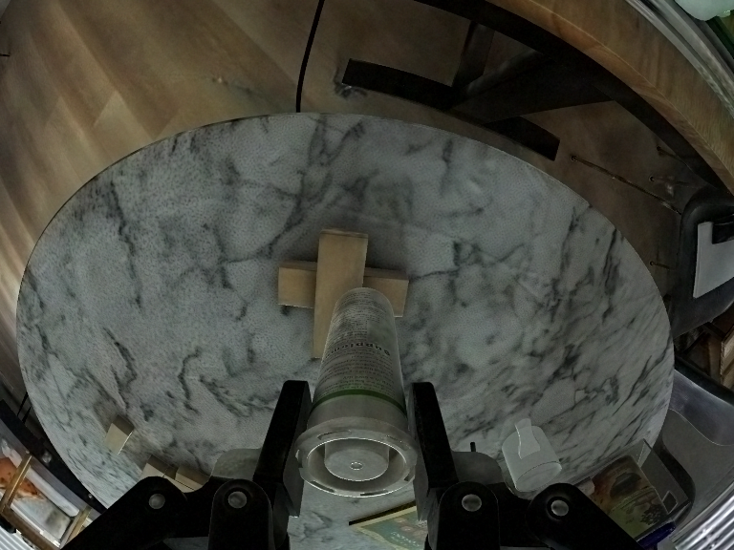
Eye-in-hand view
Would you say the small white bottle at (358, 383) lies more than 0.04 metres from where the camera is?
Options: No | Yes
Yes
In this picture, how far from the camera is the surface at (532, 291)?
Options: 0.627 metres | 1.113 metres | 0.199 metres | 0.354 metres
0.199 metres
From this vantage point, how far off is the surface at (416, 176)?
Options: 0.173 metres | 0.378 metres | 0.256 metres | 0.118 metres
0.173 metres
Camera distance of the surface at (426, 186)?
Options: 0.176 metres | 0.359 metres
0.176 metres
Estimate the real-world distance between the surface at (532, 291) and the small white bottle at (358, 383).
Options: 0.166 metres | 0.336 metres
0.166 metres
